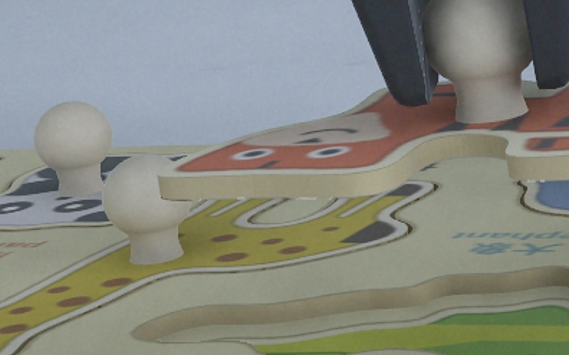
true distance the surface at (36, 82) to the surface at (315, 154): 29.1 cm
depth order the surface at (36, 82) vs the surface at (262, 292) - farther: The surface at (36, 82)
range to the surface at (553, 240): 31.2 cm
